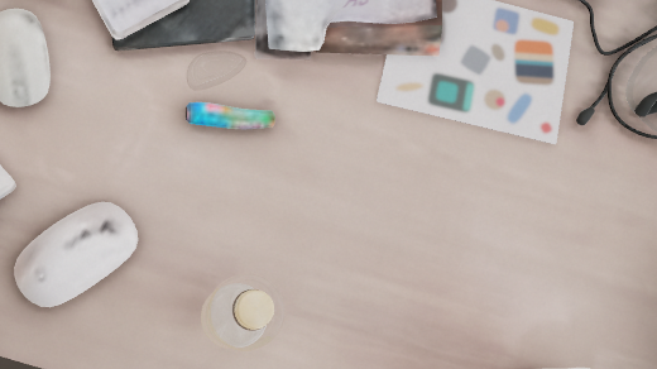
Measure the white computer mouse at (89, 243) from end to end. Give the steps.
Actual size ~ 12.4 cm
Edge pixels: (20, 290), (130, 217)
Size in the image = sqrt((130 - 20)**2 + (290 - 217)**2) = 132 px
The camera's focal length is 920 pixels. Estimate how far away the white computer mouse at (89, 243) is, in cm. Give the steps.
Distance = focal length * actual size / size in the image = 920 * 12.4 / 132 = 86.4 cm
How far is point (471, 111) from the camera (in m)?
0.995
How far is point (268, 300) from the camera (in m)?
0.698
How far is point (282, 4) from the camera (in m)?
0.980
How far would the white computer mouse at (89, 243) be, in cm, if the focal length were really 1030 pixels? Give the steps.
Distance = focal length * actual size / size in the image = 1030 * 12.4 / 132 = 96.8 cm
